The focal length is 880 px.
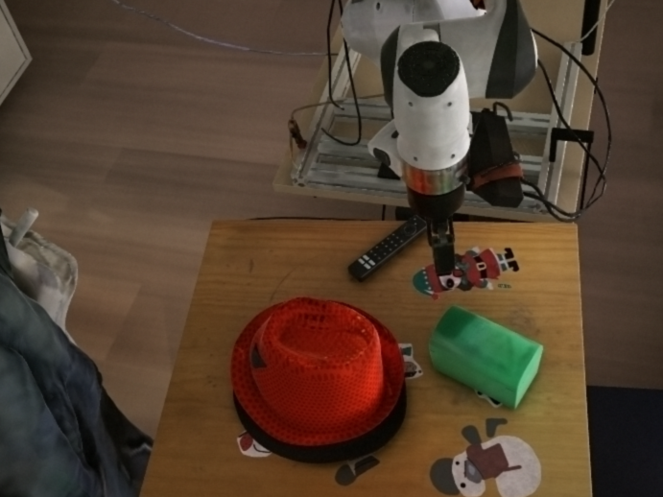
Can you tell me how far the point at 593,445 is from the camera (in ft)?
5.55

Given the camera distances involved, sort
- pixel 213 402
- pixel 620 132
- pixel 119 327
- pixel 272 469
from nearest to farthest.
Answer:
pixel 272 469 → pixel 213 402 → pixel 119 327 → pixel 620 132

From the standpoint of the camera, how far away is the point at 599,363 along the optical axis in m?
2.30

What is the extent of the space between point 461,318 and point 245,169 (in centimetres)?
180.9

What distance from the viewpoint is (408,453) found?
118.5cm

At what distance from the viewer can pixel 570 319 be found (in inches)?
50.51

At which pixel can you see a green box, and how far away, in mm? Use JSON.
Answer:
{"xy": [499, 369], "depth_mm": 1157}

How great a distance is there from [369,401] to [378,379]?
0.103 ft

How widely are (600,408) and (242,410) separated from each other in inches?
32.22

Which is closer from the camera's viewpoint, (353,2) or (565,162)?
(353,2)

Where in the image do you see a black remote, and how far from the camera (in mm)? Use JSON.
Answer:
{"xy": [381, 248], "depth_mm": 1390}

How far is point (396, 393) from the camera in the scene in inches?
46.71

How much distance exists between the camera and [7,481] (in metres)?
1.13

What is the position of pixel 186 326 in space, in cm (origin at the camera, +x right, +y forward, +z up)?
(-22.5, 136.6, -12.2)

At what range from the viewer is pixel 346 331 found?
1.16 meters

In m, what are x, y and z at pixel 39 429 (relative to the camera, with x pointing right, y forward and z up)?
(-0.382, 1.148, -0.237)

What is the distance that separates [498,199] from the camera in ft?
3.53

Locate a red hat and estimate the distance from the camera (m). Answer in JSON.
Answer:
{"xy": [342, 389], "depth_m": 1.125}

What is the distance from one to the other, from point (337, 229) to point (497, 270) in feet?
0.89

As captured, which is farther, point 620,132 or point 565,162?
point 620,132
